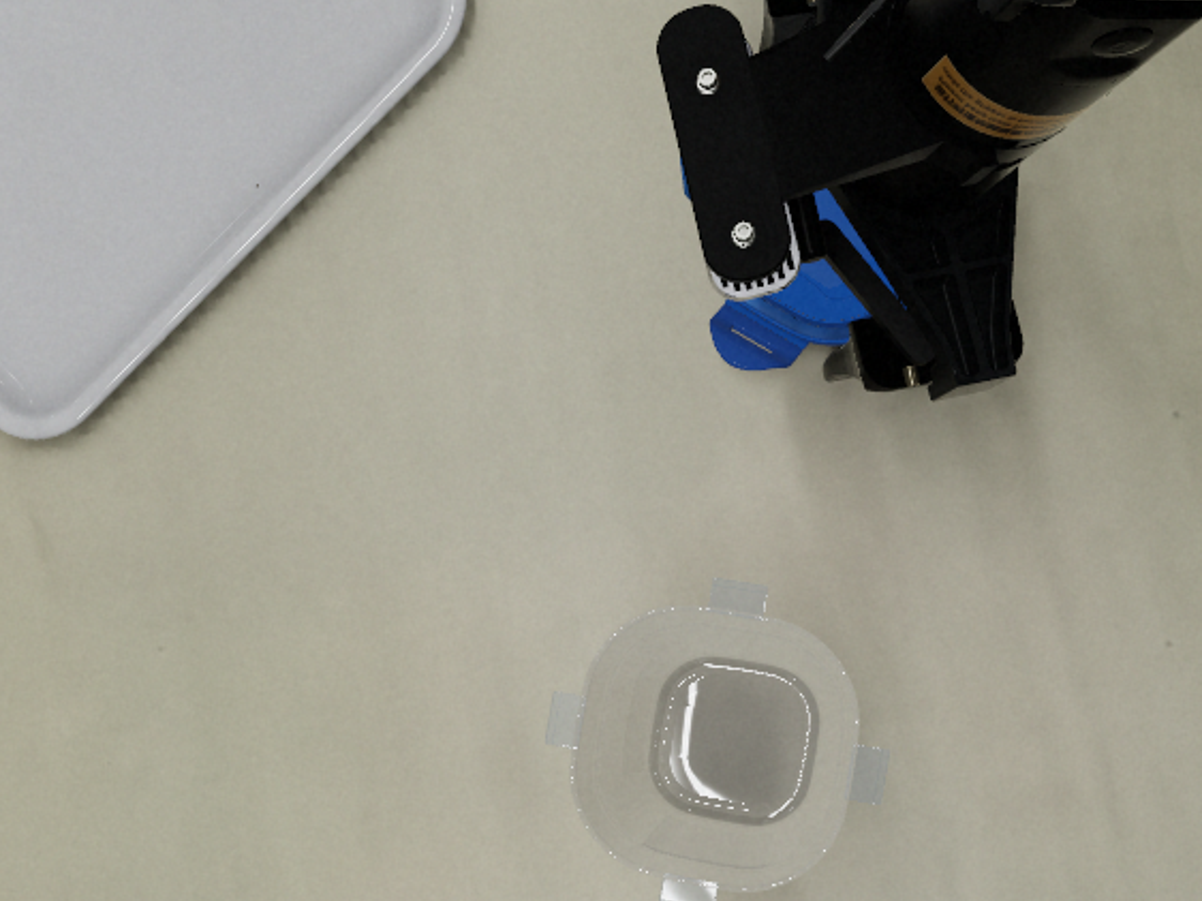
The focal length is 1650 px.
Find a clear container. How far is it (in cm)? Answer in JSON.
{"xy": [753, 756], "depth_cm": 59.7}
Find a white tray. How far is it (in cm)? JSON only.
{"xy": [150, 118], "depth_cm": 67.2}
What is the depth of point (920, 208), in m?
0.502
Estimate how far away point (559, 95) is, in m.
0.636
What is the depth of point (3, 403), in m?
0.670
